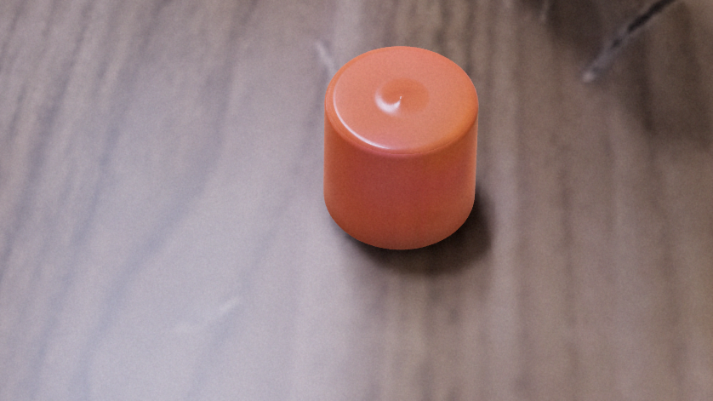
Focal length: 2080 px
Operator: Would the orange cap go between two walls 50 mm apart?
Robot: Yes
Operator: Quick one: depth of the orange cap?
Robot: The camera is 348 mm from the orange cap.
